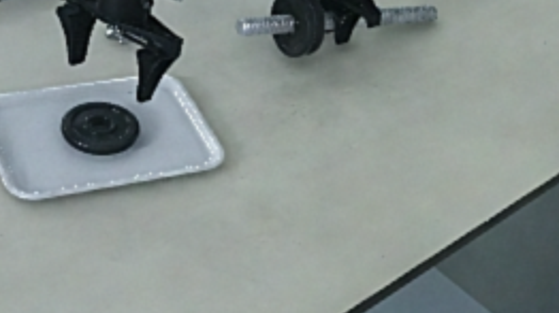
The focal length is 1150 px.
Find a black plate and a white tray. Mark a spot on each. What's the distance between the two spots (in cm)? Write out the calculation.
Black plate: at (120, 137), depth ≈ 139.9 cm
White tray: at (16, 128), depth ≈ 139.1 cm
Offset across the image ≈ 12.5 cm
Depth offset = 139.9 − 139.1 = 0.8 cm
Total distance = √(offset across the image² + depth offset²) = √(12.5² + 0.8²) = 12.5 cm
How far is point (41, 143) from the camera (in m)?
1.382
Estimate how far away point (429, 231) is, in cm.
143.1
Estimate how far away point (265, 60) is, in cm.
161.4
